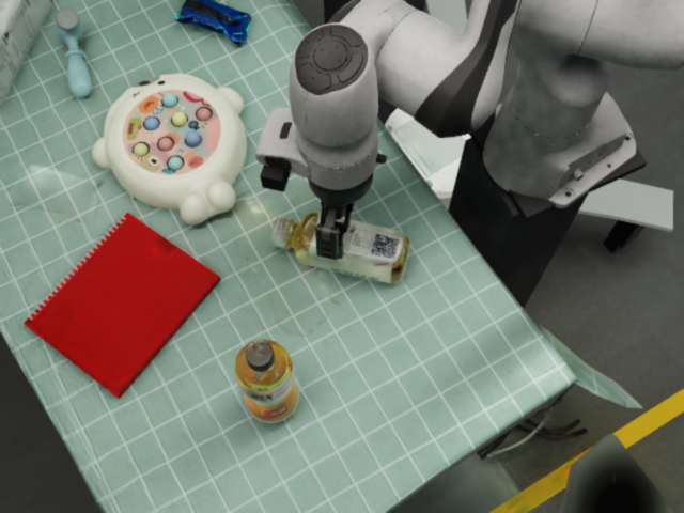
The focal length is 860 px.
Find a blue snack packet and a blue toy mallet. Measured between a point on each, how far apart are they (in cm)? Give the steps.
Blue snack packet: pixel (226, 18), depth ≈ 134.6 cm
Blue toy mallet: pixel (68, 31), depth ≈ 129.8 cm
Gap in the image plane ≈ 23.2 cm
Depth gap = 134.6 − 129.8 = 4.8 cm
Total distance = √(gap in the image plane² + depth gap²) = √(23.2² + 4.8²) = 23.7 cm
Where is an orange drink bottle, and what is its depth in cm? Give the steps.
Location: (269, 405)
Edge pixels: (240, 389), (293, 372)
Size in the image = √((293 − 240)² + (389 − 372)²) = 56 px
True size ≈ 6.3 cm
Depth = focal length × true size ÷ size in the image = 860 × 6.3 ÷ 56 = 96.8 cm
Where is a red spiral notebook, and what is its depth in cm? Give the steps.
Location: (107, 341)
Edge pixels: (70, 361), (171, 242)
Size in the image = √((171 − 70)² + (361 − 242)²) = 156 px
True size ≈ 20.8 cm
Depth = focal length × true size ÷ size in the image = 860 × 20.8 ÷ 156 = 114.7 cm
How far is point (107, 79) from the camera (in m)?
1.32
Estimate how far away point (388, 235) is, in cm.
115.4
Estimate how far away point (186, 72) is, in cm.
133.0
